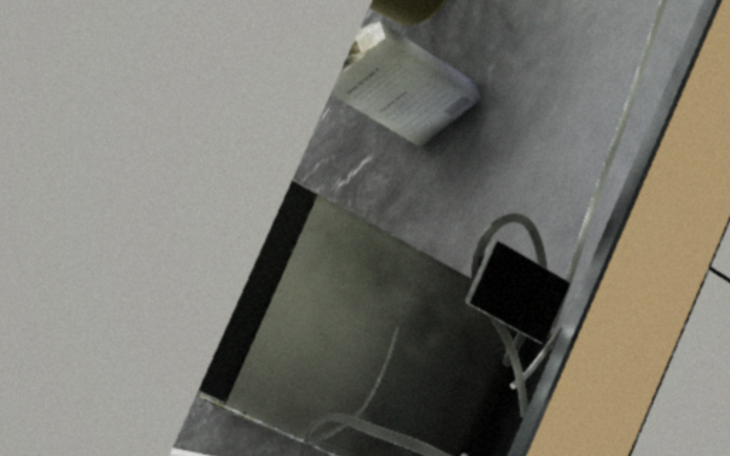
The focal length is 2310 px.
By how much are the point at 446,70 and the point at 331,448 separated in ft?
1.676

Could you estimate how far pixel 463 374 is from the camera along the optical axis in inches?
91.65

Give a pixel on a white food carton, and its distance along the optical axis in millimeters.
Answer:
(415, 98), 2550 millimeters

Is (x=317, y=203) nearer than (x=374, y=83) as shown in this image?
Yes

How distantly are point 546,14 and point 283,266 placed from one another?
557 mm

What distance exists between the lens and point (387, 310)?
7.365ft

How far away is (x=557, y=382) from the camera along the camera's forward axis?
2240 millimetres

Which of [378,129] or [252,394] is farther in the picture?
[378,129]

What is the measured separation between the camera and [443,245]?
99.61 inches

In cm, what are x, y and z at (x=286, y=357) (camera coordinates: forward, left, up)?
(217.6, 7.4, -12.1)

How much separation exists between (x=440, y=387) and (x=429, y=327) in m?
0.067

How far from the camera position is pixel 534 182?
8.113 feet

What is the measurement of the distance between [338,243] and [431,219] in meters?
0.383

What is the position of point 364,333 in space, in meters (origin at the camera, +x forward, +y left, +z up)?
(2.232, 0.001, -0.101)

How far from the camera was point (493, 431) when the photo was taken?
2.381 m

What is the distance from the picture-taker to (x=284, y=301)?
2161mm

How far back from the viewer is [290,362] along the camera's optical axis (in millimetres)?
2181

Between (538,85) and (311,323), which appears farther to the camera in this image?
(538,85)
